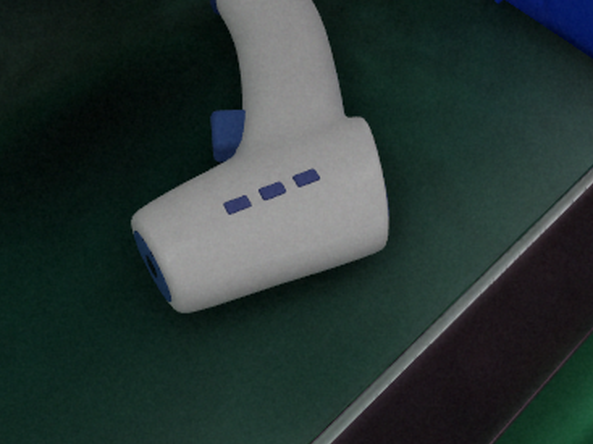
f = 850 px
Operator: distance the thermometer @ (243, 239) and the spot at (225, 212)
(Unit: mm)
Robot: 11 millimeters
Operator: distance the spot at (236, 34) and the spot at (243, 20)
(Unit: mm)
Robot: 6 millimeters
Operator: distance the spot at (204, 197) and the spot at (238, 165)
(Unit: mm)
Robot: 18 millimeters
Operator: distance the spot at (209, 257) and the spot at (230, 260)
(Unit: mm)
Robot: 7 millimeters
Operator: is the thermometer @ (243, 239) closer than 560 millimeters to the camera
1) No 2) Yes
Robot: 2
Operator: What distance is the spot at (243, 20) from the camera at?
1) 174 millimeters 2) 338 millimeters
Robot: 2
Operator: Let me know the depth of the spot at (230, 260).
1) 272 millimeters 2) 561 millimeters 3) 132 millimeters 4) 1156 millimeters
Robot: 1
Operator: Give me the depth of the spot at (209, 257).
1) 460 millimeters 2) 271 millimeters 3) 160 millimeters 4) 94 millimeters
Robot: 2
